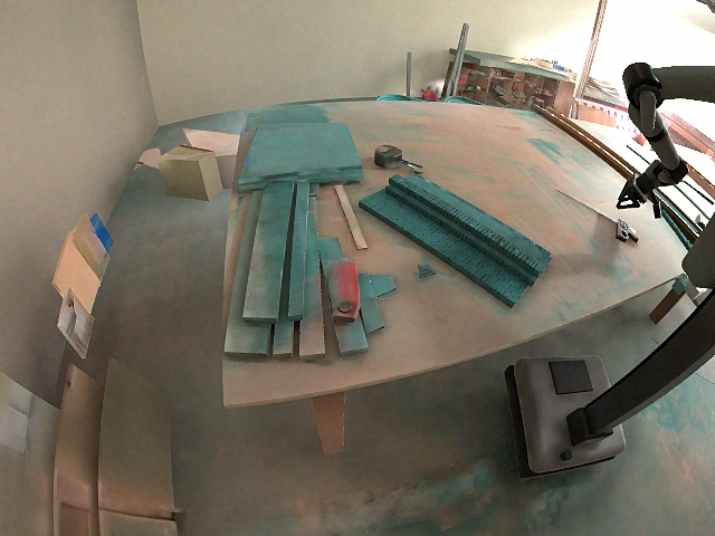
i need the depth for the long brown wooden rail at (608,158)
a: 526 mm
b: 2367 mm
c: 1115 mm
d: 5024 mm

c

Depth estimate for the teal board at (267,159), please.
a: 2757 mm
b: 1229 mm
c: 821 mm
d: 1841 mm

c

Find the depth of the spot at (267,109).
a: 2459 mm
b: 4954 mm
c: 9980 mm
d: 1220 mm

d

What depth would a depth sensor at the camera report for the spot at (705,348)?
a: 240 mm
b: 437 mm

b

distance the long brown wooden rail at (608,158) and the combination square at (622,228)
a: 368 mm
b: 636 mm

b

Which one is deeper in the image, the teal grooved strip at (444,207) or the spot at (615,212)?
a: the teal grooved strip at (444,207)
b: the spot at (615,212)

b

